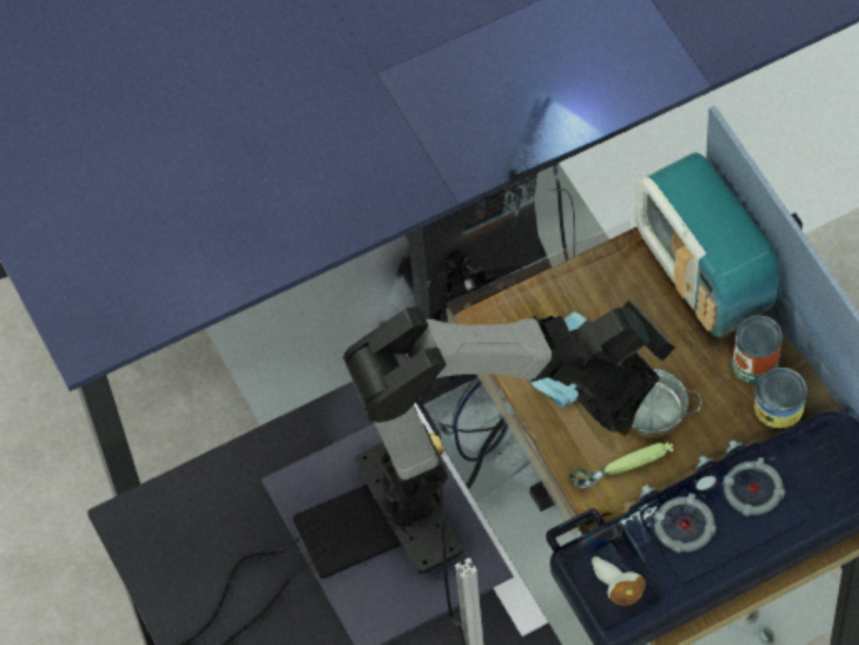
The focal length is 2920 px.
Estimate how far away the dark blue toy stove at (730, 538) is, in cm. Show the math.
Physical span ≈ 18.7 cm
Edges: (695, 468), (755, 588)
Apparent span = sqrt((755 - 695)^2 + (588 - 468)^2) = 134 px
Depth = focal length * physical span / apparent span = 2920 * 18.7 / 134 = 407.5 cm
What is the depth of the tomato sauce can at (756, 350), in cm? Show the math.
Physical span ≈ 10.0 cm
Edges: (753, 384), (761, 316)
Apparent span = sqrt((761 - 753)^2 + (384 - 316)^2) = 68 px
Depth = focal length * physical span / apparent span = 2920 * 10.0 / 68 = 429.4 cm
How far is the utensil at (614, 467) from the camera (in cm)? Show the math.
Physical span ≈ 15.0 cm
Edges: (570, 482), (673, 449)
Apparent span = sqrt((673 - 570)^2 + (482 - 449)^2) = 108 px
Depth = focal length * physical span / apparent span = 2920 * 15.0 / 108 = 405.6 cm
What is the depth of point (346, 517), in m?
3.983
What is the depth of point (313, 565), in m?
3.958
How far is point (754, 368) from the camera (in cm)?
406.6
